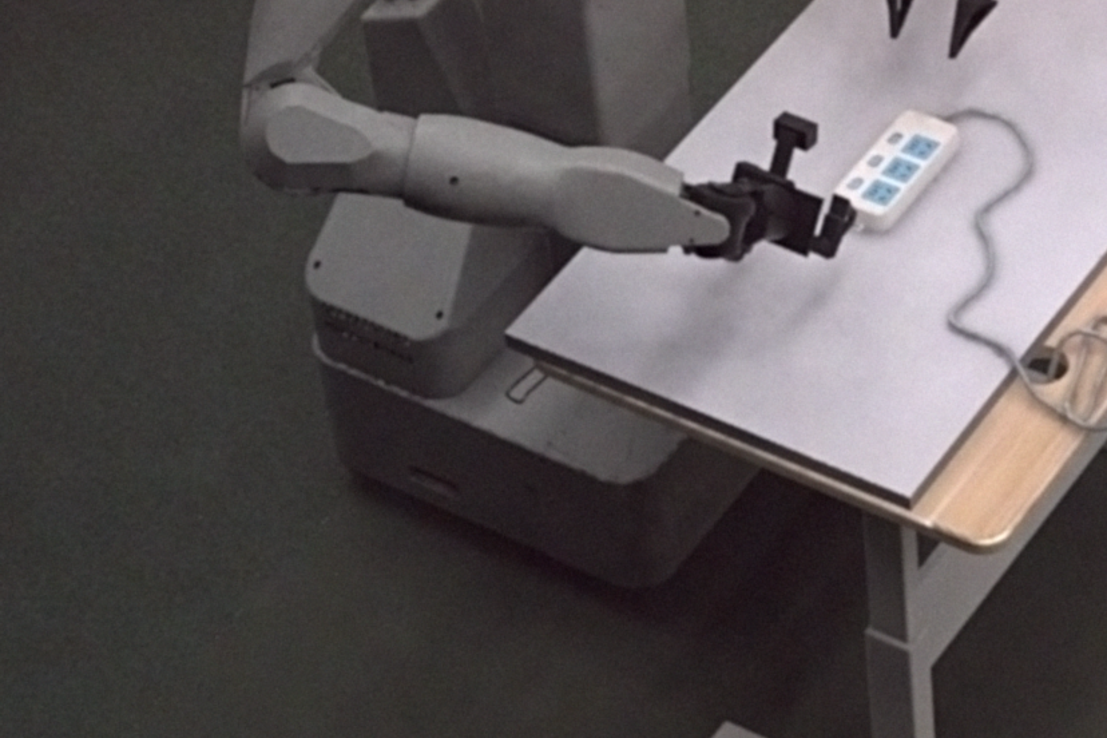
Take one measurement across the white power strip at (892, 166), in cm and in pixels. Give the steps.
Real size ≈ 7.6 cm
Edges: (871, 148), (921, 192)
Size in the image = sqrt((921 - 871)^2 + (192 - 148)^2) = 67 px
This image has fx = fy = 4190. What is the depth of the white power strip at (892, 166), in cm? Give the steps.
Depth = focal length * real size / size in the image = 4190 * 7.6 / 67 = 475.3 cm
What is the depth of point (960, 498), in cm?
432.7
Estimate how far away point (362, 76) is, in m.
5.818
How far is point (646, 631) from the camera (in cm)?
508.2
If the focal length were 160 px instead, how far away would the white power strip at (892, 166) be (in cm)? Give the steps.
Depth = focal length * real size / size in the image = 160 * 7.6 / 67 = 18.1 cm
